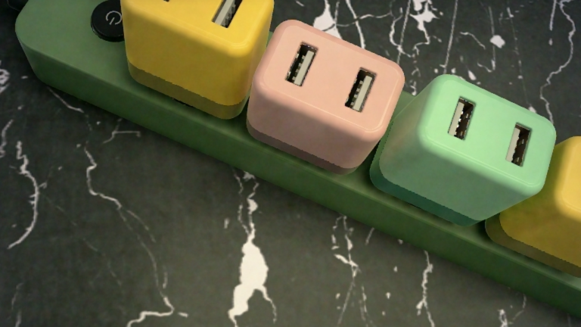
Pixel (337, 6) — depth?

0.264 m.

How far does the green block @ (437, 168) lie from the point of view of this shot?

0.171 m.

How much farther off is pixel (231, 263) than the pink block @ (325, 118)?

0.059 m.

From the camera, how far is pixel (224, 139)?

0.212 m.

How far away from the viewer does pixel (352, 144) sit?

0.170 m.

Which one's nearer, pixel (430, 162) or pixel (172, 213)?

Pixel (430, 162).

